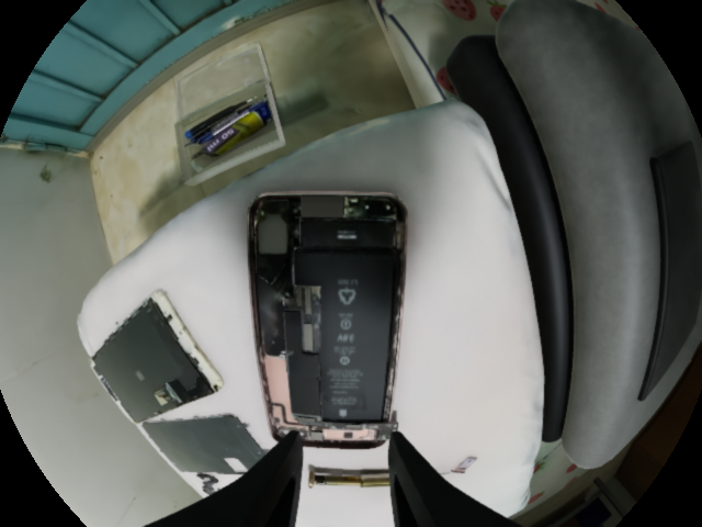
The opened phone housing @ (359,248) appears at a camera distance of 4.8 inches.
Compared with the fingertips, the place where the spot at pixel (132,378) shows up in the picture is higher.
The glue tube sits 15.5 inches from the gripper's fingertips.
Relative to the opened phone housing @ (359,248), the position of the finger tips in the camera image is lower.
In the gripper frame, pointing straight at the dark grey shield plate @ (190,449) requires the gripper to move down.
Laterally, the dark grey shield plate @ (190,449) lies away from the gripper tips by 5.5 inches left.
